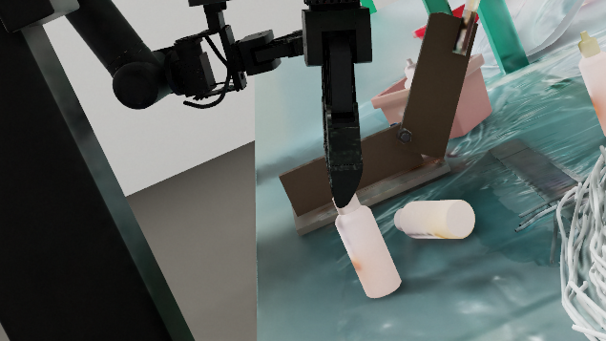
Along the viewing direction, how far away is the brown angled metal bracket located at [411, 165]?
1.29 m

Which object lies further away from the lens, the spot at pixel [481, 75] or the squeeze bottle located at [354, 223]?
the spot at pixel [481, 75]

Please compute the straight-line distance between the spot at pixel [582, 101] and the squeeze bottle located at [354, 223].
0.50 m

